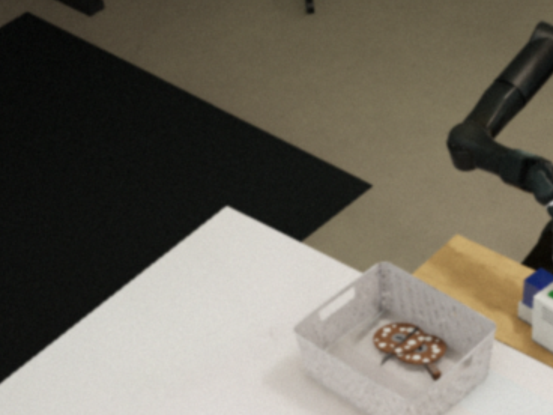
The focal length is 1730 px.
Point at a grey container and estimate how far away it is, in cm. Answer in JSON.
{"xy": [398, 399], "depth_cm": 346.7}
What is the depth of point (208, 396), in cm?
365.9
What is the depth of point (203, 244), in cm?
401.5
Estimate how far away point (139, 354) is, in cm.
375.6
